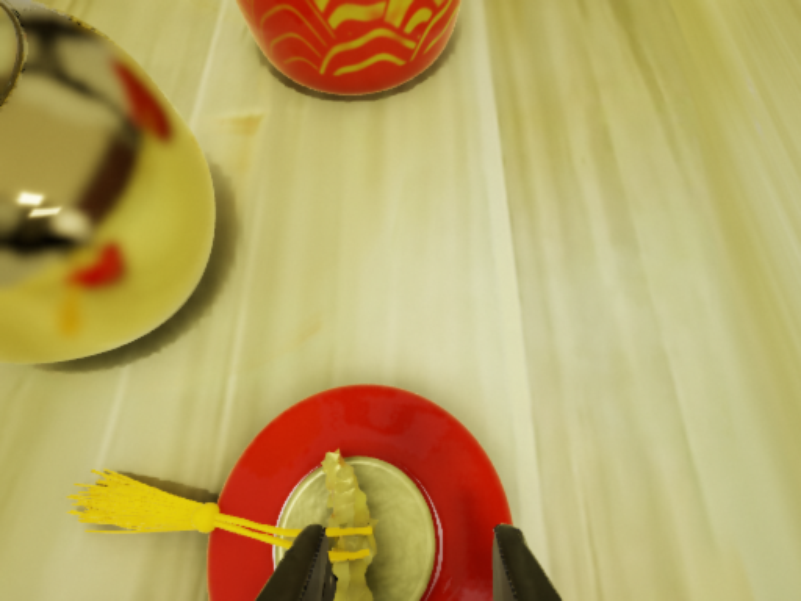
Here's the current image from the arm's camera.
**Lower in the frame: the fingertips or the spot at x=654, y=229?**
the fingertips

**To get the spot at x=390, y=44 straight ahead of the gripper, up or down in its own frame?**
up

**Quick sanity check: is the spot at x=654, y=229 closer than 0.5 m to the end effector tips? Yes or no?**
yes

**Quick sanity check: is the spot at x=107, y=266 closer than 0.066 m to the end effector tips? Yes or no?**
no

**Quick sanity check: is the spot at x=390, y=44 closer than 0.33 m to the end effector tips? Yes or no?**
yes

